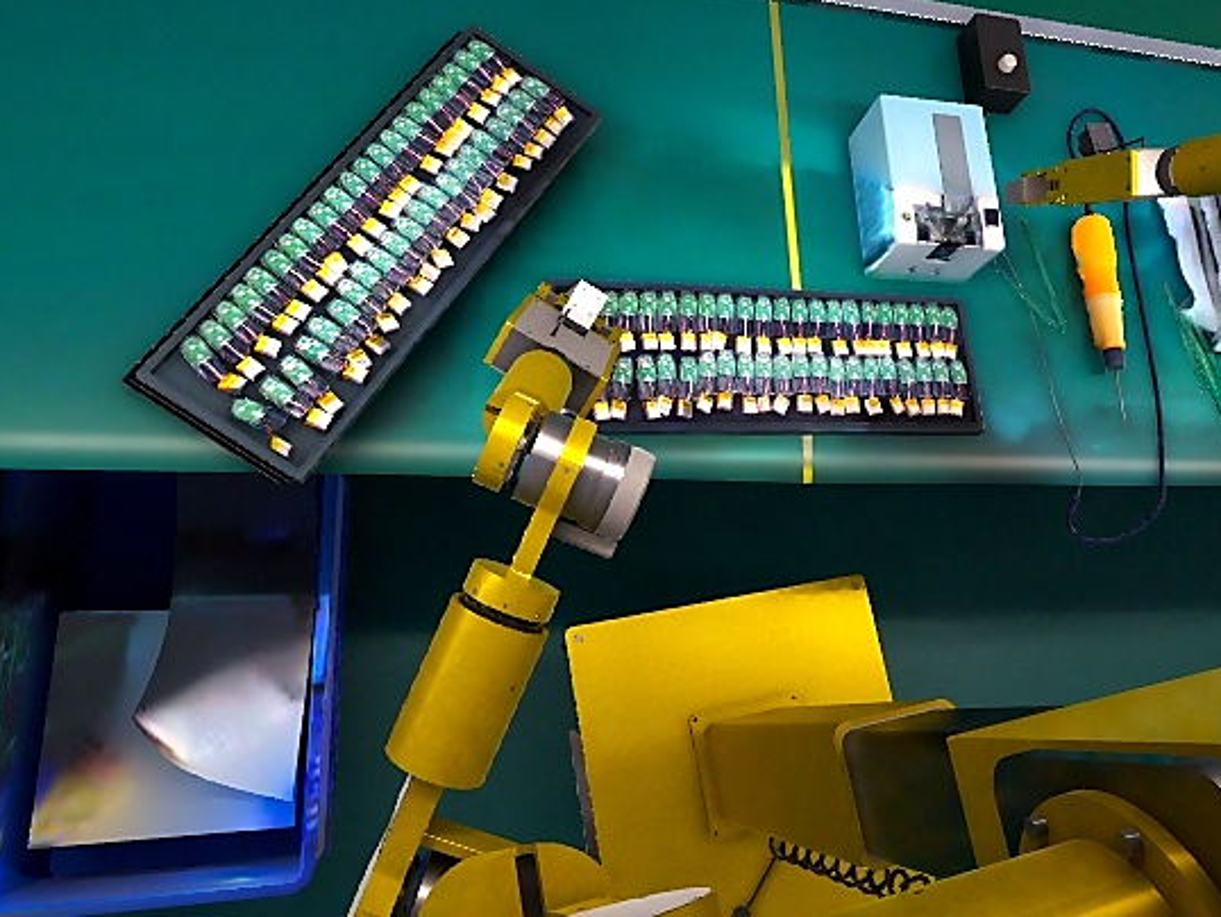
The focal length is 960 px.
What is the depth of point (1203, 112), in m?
1.334
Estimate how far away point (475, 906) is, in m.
0.419
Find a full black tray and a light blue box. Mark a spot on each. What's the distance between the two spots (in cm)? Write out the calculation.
Full black tray: pixel (455, 278), depth ≈ 91.8 cm
Light blue box: pixel (927, 212), depth ≈ 104.8 cm
Difference across the image ≈ 49.0 cm
Depth difference = 104.8 - 91.8 = 13.0 cm
Straight-line distance = √(difference across the image² + depth difference²) = √(49.0² + 13.0²) = 50.7 cm
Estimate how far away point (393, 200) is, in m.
0.908
